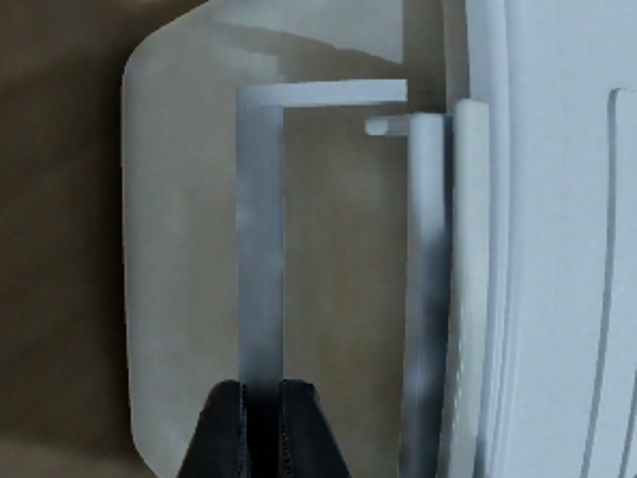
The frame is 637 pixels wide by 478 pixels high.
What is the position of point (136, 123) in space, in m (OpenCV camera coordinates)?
(-0.053, -0.034, 0.180)

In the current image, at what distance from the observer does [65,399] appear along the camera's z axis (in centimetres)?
19.2

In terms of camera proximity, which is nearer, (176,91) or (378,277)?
(378,277)

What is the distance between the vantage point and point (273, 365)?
0.314 ft

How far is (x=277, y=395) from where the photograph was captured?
0.097 meters

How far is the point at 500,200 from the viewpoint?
8.1 centimetres

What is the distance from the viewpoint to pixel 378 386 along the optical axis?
0.108 meters

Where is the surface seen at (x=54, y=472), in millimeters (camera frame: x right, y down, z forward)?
(-84, 80, 191)

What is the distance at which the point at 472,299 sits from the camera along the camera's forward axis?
8.1cm

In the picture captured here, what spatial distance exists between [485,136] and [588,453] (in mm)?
69

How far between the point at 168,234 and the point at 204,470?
101mm

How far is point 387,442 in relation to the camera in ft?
0.352

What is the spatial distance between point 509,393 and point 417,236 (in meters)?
0.026

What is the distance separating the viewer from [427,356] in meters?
0.083

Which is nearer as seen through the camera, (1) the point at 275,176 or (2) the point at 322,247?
(1) the point at 275,176

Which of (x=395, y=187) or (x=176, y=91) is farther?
(x=176, y=91)
